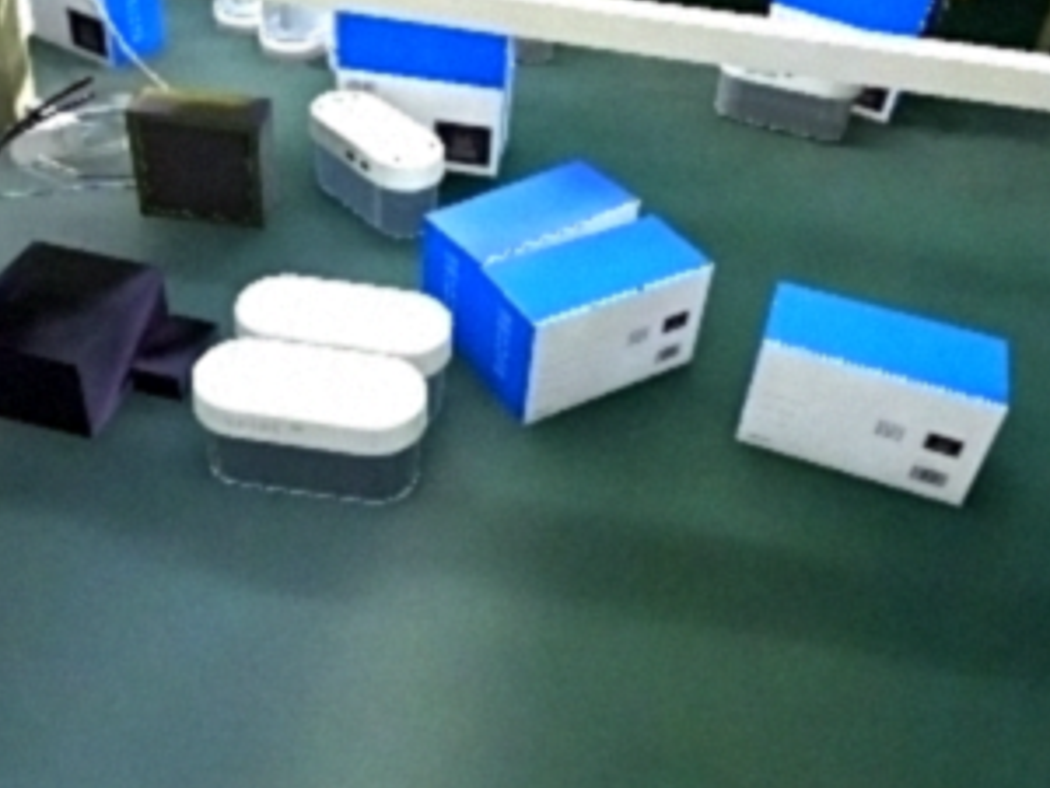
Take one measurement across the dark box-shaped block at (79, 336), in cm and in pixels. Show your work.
True size: about 15.7 cm
Endpoints: (58, 430), (98, 252)
Apparent size = sqrt((98 - 58)^2 + (430 - 252)^2) = 182 px
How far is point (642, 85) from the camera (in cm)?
145.4
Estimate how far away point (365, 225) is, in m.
1.140
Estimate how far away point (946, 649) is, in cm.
76.8
